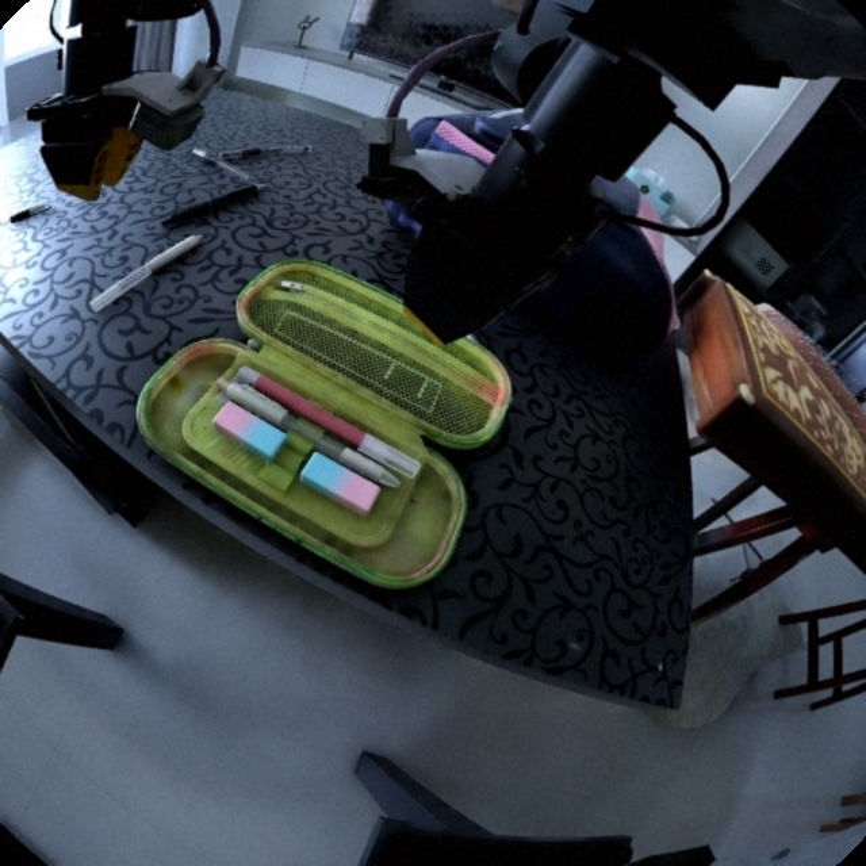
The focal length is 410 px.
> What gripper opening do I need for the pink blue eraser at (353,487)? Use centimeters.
2.1 centimeters
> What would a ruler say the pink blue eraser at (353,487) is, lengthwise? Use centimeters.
4.7 centimeters
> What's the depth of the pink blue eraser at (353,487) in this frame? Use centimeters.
24.4 centimeters
